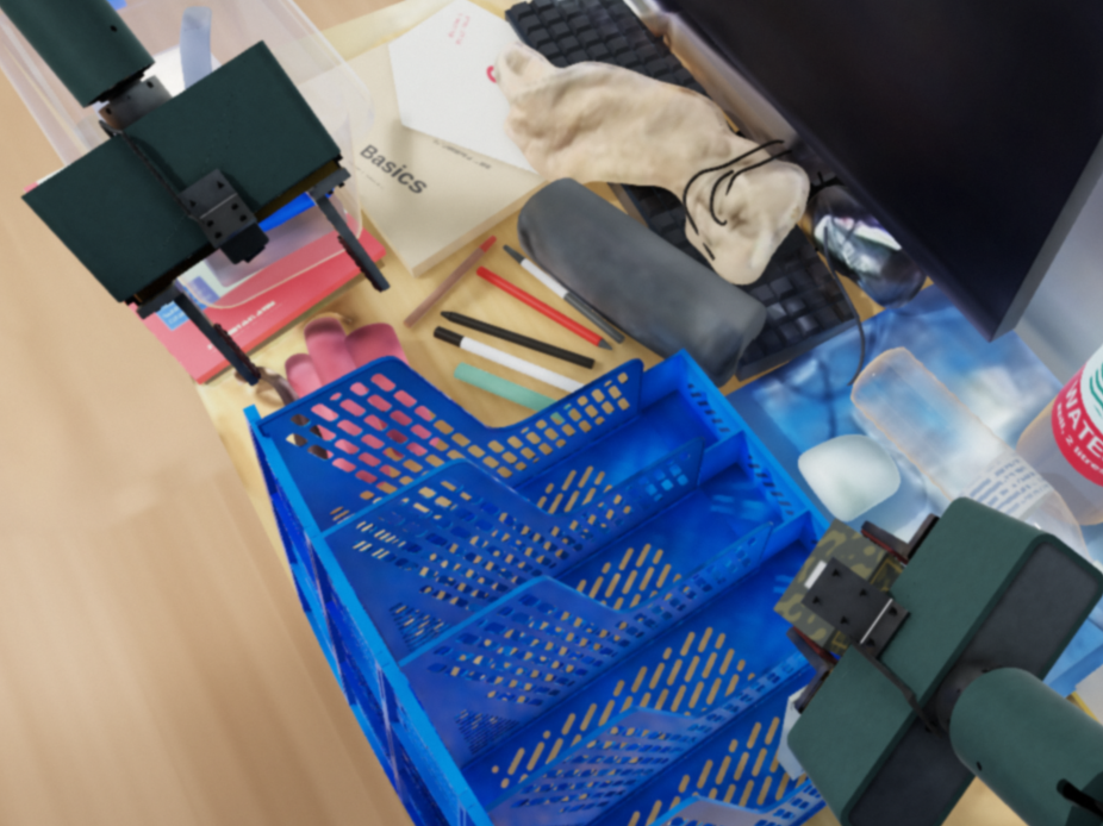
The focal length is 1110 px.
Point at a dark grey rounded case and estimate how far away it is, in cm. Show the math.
Pixel: (598, 238)
Edge pixels: (523, 205), (743, 351)
Apparent size = √((743 − 523)² + (351 − 205)²) = 264 px
Real size ≈ 22.1 cm
Depth = focal length × real size / apparent size = 1110 × 22.1 / 264 = 92.9 cm
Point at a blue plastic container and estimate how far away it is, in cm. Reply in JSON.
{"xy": [711, 515], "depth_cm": 85.7}
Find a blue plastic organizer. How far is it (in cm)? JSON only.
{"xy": [454, 805], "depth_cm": 55.6}
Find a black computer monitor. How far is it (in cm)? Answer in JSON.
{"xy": [895, 49], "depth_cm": 77.8}
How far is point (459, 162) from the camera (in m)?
1.005
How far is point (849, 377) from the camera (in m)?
0.912
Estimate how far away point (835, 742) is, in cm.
50.4
